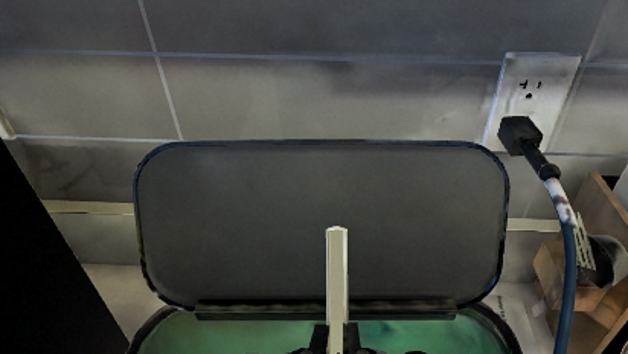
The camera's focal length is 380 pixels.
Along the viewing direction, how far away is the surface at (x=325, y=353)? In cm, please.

The range from the camera to the surface at (x=325, y=353) is 16.1 cm.

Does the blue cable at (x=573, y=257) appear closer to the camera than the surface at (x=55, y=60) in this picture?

yes

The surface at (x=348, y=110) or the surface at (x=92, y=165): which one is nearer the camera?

Comparing the surface at (x=348, y=110) and the surface at (x=92, y=165), the smaller distance from the camera belongs to the surface at (x=348, y=110).

